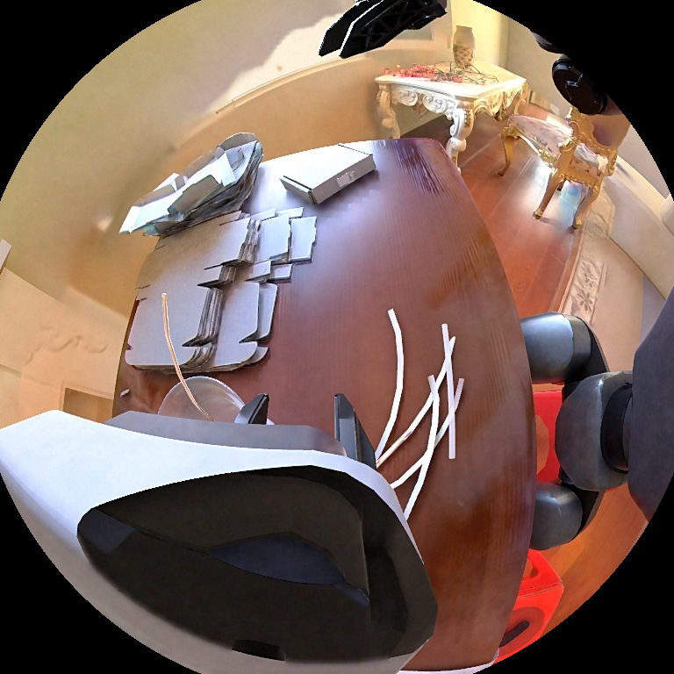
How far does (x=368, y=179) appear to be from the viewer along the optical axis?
33.2cm

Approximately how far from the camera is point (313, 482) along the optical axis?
19mm

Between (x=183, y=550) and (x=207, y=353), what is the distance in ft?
0.932

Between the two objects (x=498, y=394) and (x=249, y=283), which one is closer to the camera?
(x=498, y=394)

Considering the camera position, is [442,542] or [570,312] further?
[570,312]

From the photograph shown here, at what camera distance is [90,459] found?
1.1cm

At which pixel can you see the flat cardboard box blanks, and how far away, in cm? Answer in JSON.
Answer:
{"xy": [181, 251], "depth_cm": 32.1}

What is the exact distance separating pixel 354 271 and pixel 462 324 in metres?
0.131

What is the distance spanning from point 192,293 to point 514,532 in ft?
1.490

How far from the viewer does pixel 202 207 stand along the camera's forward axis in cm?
32.3

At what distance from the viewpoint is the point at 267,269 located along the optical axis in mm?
290

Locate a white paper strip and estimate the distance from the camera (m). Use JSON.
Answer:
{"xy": [397, 400], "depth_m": 0.217}

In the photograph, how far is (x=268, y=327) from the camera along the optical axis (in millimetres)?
270

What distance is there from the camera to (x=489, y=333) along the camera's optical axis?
0.222 m

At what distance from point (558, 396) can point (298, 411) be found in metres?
0.610

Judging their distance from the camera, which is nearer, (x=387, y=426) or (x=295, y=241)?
(x=387, y=426)

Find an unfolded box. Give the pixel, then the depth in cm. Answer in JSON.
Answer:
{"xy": [202, 172], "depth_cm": 37.1}

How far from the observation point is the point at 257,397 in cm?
12.6

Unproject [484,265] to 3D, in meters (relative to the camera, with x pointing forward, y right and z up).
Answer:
(0.248, 0.172, 0.083)

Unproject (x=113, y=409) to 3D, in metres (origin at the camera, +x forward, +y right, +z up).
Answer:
(0.288, -0.373, -0.121)
